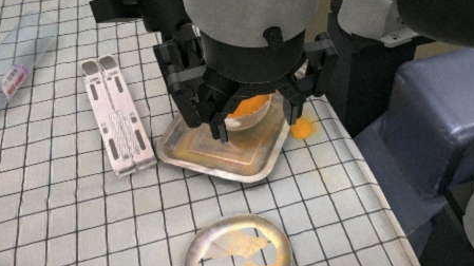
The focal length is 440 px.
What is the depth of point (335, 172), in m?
0.663
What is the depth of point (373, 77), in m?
0.918
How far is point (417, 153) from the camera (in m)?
0.793
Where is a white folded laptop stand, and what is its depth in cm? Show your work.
Position in the image: (125, 116)
Edge pixels: (97, 121), (134, 106)
Span in pixels = sqrt((134 - 97)**2 + (121 - 106)**2) = 40 px
True span ~ 6.2 cm
Depth = focal length * true span / span in pixels = 440 * 6.2 / 40 = 68.2 cm
